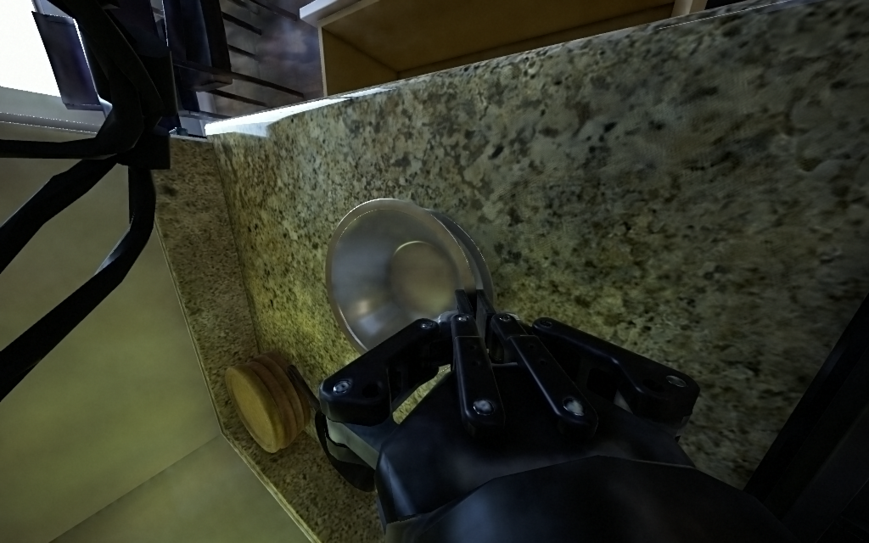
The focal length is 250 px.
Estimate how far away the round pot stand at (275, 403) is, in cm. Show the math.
True span ≈ 16.9 cm
Opposite edges: (257, 362), (292, 441)
Apparent span = √((292 − 257)² + (441 − 362)²) = 86 px
Depth = focal length × true span ÷ apparent span = 250 × 16.9 ÷ 86 = 49.1 cm
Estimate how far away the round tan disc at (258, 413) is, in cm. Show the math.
True span ≈ 18.0 cm
Opposite edges: (234, 365), (277, 450)
Apparent span = √((277 − 234)² + (450 − 365)²) = 95 px
Depth = focal length × true span ÷ apparent span = 250 × 18.0 ÷ 95 = 47.4 cm
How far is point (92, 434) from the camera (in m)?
0.424
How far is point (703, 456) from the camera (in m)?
0.182
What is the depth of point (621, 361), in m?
0.095
